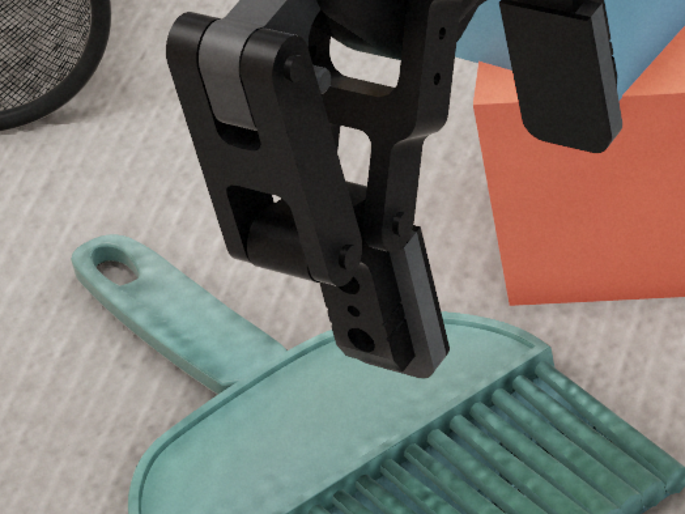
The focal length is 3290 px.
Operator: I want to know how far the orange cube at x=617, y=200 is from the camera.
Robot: 85.9 cm.
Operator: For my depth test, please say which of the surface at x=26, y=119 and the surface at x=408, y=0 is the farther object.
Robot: The surface at x=26, y=119.
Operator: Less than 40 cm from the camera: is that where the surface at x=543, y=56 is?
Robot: No.
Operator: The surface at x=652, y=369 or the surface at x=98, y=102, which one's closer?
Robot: The surface at x=652, y=369.
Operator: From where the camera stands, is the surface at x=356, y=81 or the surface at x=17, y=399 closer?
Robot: The surface at x=356, y=81.
